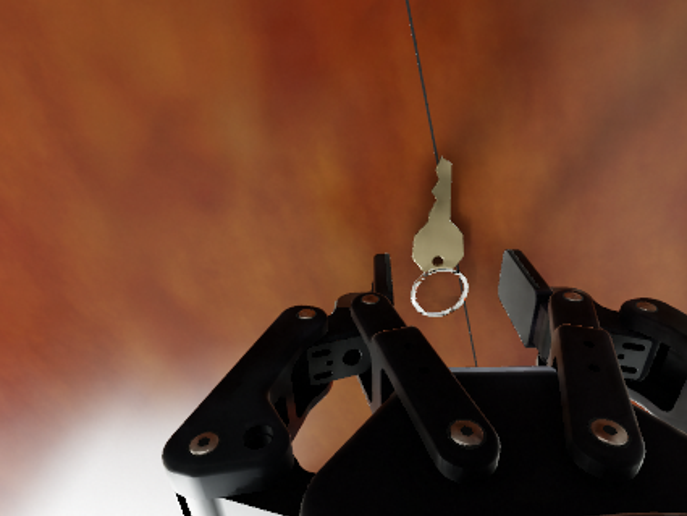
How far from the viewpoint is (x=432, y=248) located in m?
0.174

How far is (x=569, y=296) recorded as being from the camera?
0.383 feet

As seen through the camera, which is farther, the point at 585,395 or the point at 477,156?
the point at 477,156

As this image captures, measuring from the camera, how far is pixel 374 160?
164 millimetres

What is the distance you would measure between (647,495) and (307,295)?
0.477ft

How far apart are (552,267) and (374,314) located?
0.105m

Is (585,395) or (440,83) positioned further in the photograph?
(440,83)

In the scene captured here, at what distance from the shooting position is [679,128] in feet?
0.496

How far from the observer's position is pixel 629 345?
110 millimetres

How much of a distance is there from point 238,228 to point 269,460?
119 millimetres

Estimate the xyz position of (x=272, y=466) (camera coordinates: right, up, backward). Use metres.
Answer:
(-0.013, -0.039, -0.075)

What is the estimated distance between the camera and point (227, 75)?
156 millimetres

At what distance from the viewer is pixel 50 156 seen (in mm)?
173

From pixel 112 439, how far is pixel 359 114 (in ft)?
0.730

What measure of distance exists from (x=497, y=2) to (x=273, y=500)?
157 mm

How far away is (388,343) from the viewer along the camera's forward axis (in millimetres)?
95

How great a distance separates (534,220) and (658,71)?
0.064m

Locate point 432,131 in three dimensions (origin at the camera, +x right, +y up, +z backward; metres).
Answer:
(0.034, 0.046, -0.158)

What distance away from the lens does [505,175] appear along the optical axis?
0.534 ft

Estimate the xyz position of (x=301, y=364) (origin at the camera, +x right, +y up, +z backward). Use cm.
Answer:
(-1.1, -3.2, -11.9)
